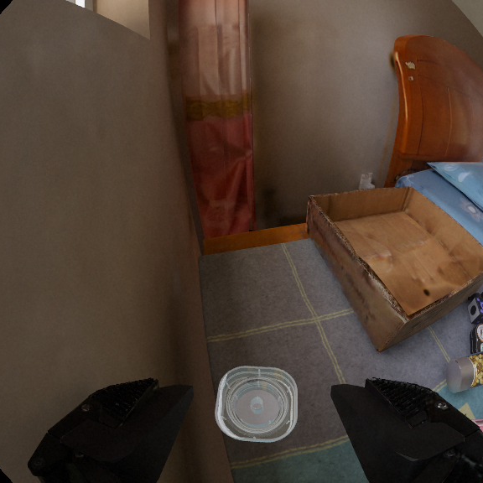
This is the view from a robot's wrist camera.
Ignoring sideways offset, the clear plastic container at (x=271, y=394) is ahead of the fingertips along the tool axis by 5 centimetres.
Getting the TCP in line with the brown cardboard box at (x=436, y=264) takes 30 centimetres to the right and 8 centimetres up.
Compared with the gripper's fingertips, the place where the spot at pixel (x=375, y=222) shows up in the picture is higher.
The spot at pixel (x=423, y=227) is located 44 centimetres from the end effector's fingertips.
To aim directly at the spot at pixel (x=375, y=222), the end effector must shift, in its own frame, up.
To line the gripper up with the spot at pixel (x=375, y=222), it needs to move 22 centimetres to the right.
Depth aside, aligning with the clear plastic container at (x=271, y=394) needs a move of 1 centimetre to the right and 4 centimetres down.
